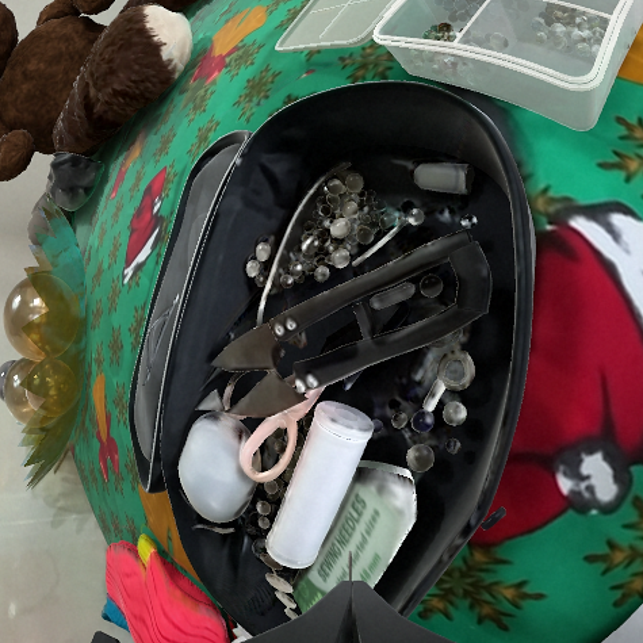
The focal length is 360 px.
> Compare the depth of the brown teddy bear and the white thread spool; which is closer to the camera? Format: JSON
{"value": "white thread spool"}
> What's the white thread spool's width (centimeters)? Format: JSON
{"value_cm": 1.7}
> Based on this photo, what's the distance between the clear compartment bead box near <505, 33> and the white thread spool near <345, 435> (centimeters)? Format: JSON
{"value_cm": 15.5}
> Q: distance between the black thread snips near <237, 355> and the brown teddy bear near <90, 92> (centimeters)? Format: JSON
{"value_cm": 45.1}
